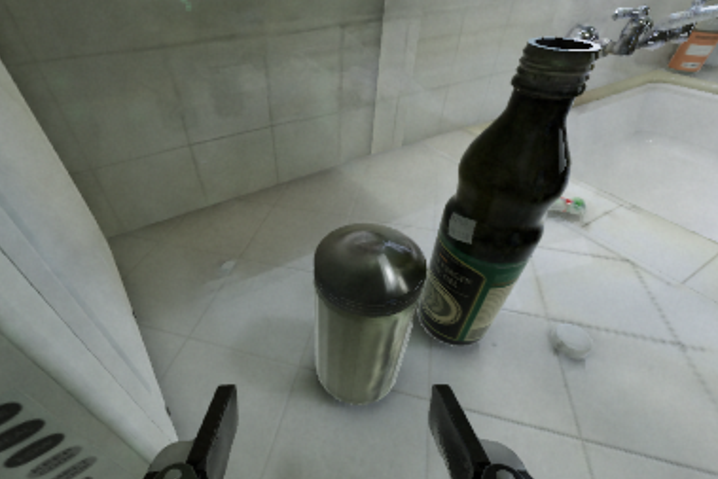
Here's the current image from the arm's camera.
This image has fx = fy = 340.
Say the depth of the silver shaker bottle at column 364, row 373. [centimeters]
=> About 23.0 centimeters from the camera.
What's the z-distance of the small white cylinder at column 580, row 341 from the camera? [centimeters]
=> 29.4 centimeters.
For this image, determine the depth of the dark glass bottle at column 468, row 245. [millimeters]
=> Its depth is about 228 millimeters.
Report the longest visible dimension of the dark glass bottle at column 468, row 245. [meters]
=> I'd say 0.229 meters.
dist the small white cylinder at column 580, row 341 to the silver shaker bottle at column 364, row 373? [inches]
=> Close to 8.1 inches.
